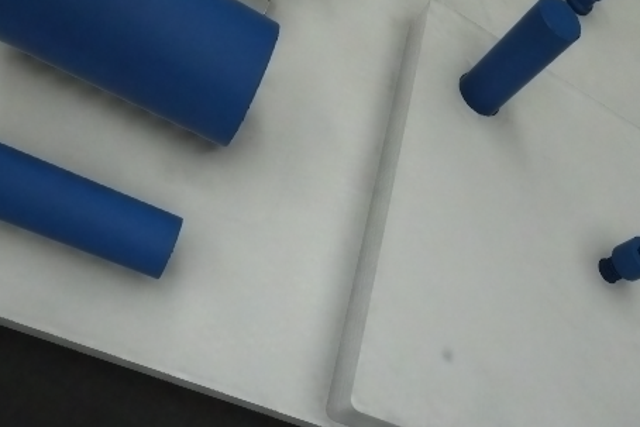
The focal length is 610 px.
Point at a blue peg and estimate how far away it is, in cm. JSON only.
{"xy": [561, 28], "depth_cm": 17.2}
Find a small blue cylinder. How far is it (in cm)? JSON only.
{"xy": [636, 264], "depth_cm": 18.9}
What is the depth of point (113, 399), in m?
0.140
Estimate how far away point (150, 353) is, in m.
0.140
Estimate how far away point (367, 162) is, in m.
0.190
